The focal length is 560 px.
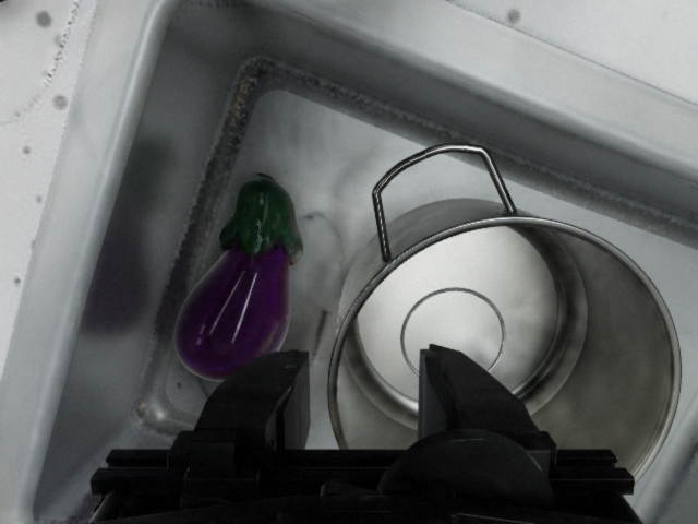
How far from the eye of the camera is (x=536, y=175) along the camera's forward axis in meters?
0.201

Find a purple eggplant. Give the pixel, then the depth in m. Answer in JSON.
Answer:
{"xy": [256, 273], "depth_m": 0.194}

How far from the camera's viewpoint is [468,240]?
8.14 inches

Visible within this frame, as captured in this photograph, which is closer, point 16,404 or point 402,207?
point 16,404

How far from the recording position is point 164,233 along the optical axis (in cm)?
18.3

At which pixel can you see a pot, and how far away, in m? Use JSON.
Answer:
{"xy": [608, 367], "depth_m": 0.185}

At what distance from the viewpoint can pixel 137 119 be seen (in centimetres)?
13.2

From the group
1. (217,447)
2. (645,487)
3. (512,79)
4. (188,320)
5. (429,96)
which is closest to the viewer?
(217,447)

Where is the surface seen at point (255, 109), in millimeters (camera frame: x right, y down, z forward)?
(-33, -53, 198)

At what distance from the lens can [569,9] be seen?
0.418 ft

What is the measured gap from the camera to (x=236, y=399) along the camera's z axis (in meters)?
0.115

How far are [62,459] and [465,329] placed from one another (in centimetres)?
14.1

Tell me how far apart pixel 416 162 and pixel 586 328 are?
102 millimetres

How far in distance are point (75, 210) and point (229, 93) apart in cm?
7.6

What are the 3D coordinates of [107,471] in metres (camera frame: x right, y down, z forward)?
(-0.045, 0.039, 0.106)

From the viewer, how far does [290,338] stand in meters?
0.216

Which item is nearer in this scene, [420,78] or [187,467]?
[187,467]

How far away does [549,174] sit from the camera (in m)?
0.200

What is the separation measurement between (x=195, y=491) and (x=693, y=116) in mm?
134
